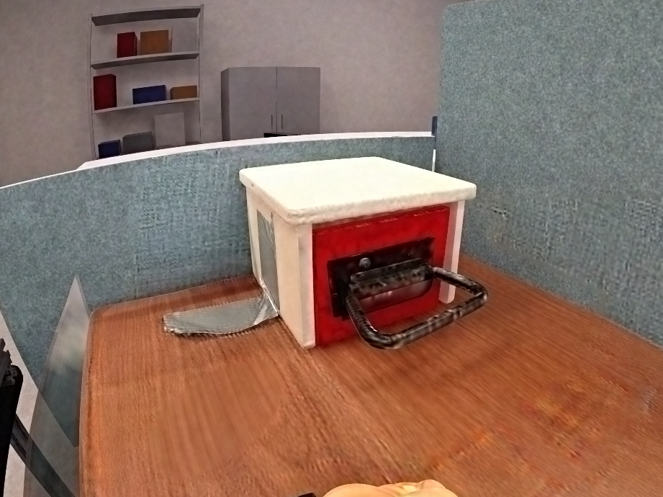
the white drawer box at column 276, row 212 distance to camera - 23.8 cm
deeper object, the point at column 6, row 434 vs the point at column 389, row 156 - the point at column 389, row 156
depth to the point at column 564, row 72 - 27.1 cm
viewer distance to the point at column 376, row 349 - 26.1 cm
